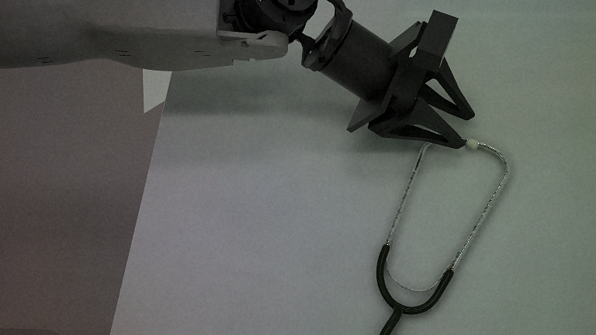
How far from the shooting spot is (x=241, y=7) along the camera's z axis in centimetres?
69.5

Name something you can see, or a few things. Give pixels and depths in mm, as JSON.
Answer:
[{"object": "stethoscope", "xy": [446, 274], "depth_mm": 694}, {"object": "long black tube", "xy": [394, 316], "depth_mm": 677}]

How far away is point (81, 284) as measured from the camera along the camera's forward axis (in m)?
1.594

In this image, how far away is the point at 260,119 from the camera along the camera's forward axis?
82.3 cm

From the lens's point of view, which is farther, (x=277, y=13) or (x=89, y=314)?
(x=89, y=314)

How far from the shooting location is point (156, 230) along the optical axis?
2.544 ft

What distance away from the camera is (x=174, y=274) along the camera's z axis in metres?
0.748

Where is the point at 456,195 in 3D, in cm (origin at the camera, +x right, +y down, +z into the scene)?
(15.2, 2.7, 74.2)

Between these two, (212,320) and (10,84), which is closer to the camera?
(212,320)

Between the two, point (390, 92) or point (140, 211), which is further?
point (140, 211)

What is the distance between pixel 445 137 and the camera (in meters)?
0.727

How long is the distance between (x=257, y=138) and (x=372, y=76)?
167mm

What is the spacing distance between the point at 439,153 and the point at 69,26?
370 mm

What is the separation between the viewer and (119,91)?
183.4 centimetres

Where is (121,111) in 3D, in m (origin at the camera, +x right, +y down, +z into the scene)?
(-0.411, -0.131, 1.803)

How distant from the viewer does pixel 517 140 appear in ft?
2.495

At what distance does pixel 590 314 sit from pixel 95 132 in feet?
4.414

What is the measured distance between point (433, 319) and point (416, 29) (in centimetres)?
25.5
